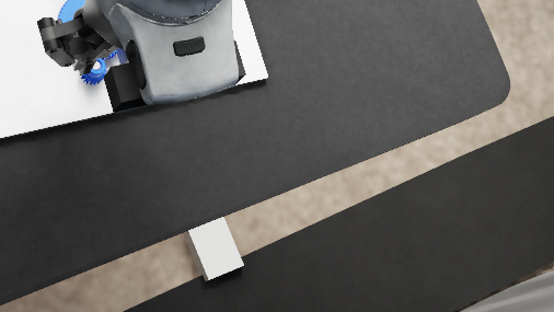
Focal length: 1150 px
Operator: Give the depth of pixel <364, 186> relative to the camera. In feet, please. No need to be exact. Leave out the unit.
Robot: 6
Operator: Could you estimate how far pixel <77, 182> is from the camera in feet? No need to be exact. Leave out the unit.
Robot: 3
Operator: Tell me the distance from the viewpoint to pixel <7, 307>. In feet, please. No need to be exact. Leave out the unit.
Robot: 6
